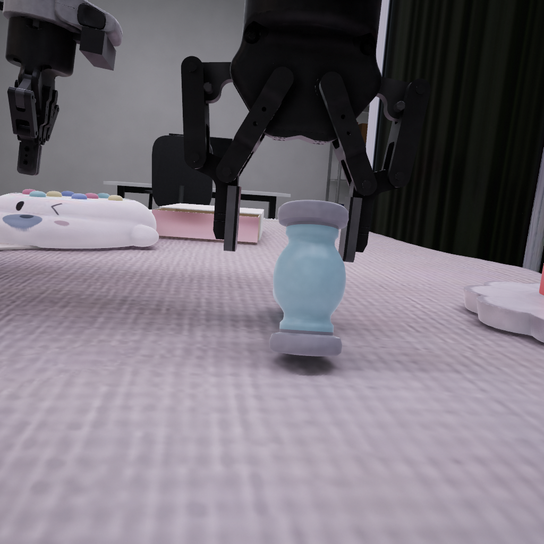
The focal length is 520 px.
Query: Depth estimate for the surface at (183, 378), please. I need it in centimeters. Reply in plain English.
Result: It's about 21.4 cm away.
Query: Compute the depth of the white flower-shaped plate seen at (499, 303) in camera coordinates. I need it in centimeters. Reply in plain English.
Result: 34.1 cm.
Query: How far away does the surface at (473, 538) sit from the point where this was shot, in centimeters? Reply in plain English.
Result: About 12.5 cm from the camera.
